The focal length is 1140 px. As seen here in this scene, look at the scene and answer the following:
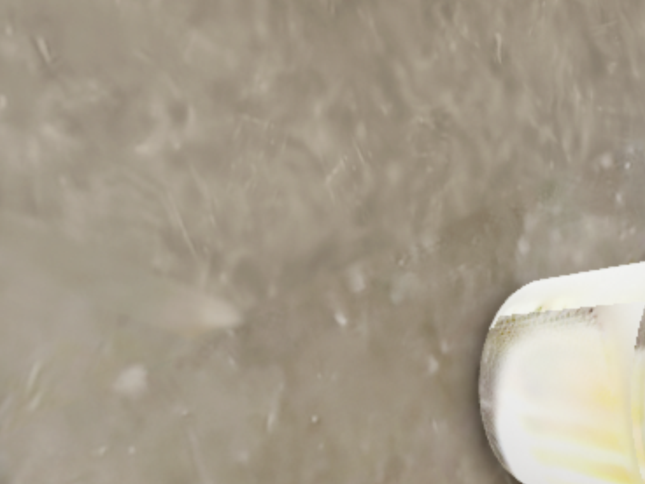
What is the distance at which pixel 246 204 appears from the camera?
1.143 feet

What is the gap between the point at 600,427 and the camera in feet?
1.246

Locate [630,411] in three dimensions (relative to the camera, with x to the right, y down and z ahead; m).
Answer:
(0.097, 0.054, 0.370)

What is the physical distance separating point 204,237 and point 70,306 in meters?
0.050

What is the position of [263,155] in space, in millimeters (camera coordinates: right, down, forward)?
(-18, -27, 355)

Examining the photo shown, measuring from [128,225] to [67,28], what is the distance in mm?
56

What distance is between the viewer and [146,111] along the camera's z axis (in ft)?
1.060

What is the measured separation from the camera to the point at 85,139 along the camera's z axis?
0.308 metres

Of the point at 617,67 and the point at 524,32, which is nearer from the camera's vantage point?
the point at 524,32

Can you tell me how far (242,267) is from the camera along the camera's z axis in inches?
13.64

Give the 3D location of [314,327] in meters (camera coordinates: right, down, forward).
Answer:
(-0.003, 0.027, 0.367)

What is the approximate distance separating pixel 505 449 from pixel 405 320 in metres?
0.064

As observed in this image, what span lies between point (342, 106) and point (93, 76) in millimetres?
98

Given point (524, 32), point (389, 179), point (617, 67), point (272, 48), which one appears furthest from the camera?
point (617, 67)

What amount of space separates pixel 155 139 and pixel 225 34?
0.142 ft

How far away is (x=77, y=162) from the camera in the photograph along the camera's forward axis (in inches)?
12.05

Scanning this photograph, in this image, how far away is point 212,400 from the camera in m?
0.336

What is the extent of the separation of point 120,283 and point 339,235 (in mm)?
89

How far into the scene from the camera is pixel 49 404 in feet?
0.972

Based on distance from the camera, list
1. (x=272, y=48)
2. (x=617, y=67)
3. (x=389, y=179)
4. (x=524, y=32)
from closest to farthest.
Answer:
(x=272, y=48) → (x=389, y=179) → (x=524, y=32) → (x=617, y=67)

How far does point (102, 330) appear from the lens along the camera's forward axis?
0.309 meters

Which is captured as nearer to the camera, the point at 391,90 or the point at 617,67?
the point at 391,90

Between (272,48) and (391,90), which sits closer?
(272,48)
